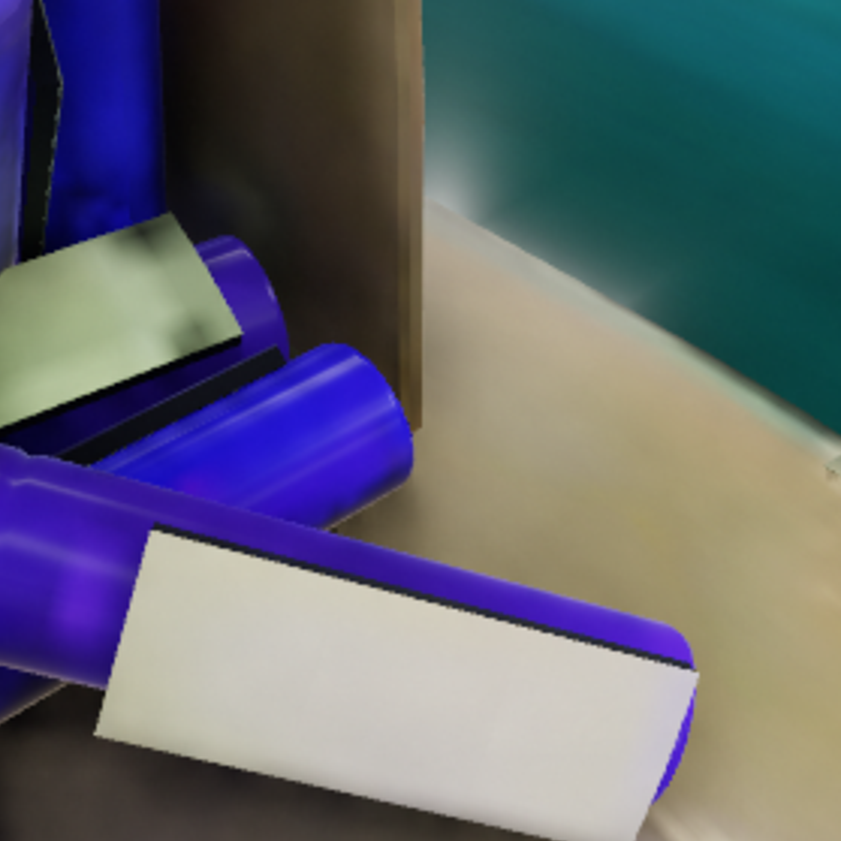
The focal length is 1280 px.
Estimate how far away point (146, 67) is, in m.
0.144
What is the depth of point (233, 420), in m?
0.135
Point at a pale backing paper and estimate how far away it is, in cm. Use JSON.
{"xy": [188, 631], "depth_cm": 10.4}
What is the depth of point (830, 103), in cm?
23.4
